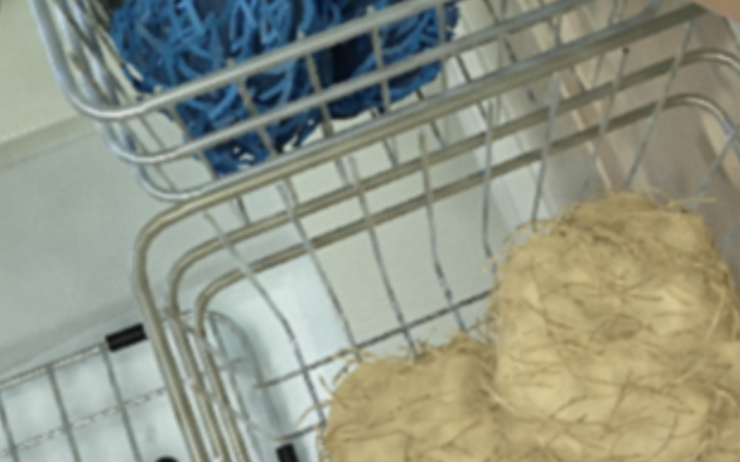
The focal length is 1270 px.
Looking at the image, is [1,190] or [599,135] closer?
[599,135]

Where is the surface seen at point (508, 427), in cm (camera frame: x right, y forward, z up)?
(2.5, 23.1, -3.6)

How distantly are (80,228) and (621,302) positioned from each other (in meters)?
0.356

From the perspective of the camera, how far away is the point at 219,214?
59.1 cm

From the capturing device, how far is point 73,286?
1.994ft

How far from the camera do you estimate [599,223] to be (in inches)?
9.62

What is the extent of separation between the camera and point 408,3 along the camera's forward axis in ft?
0.616

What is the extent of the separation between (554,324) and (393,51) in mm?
63

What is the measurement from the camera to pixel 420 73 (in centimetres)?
25.8

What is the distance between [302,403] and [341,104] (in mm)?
411

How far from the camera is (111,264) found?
600mm

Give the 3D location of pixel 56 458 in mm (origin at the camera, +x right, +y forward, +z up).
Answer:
(-155, 660, -113)

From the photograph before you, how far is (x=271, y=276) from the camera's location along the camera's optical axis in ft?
2.206

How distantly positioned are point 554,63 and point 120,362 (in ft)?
1.687

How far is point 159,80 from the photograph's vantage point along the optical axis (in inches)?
9.16
